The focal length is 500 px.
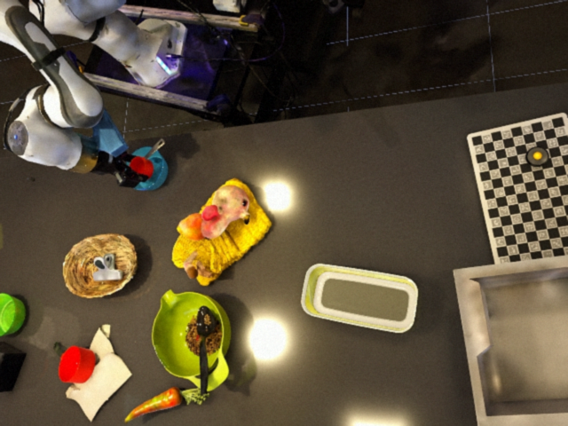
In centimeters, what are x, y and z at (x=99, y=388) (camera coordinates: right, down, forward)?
(-46.0, 43.8, 124.9)

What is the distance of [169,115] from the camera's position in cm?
257.0

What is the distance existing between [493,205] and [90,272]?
1.024m

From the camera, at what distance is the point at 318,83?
2.313 m

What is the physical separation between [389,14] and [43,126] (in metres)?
1.726

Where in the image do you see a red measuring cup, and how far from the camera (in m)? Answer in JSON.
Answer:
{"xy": [139, 165], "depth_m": 1.355}

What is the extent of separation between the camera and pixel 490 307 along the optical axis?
38.80 inches

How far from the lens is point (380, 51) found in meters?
2.242

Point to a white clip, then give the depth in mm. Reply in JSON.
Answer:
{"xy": [106, 268], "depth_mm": 1305}

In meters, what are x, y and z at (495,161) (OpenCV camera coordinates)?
(0.442, -0.108, 1.045)

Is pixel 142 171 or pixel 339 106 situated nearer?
pixel 142 171

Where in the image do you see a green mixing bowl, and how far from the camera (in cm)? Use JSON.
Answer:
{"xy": [175, 335], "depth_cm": 120.3}

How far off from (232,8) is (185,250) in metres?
0.741

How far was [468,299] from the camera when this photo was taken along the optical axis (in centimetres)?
86.2

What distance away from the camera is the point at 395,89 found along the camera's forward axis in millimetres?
2174

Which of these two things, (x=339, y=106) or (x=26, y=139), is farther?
(x=339, y=106)

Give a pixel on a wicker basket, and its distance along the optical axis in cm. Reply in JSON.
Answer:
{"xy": [113, 287], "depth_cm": 128.9}

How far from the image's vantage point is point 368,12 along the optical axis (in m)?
2.311

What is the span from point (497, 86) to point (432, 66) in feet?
0.923

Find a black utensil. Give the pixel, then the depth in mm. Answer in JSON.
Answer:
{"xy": [202, 316], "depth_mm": 1199}

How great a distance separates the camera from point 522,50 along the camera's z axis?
79.70 inches

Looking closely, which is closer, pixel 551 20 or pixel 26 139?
pixel 26 139
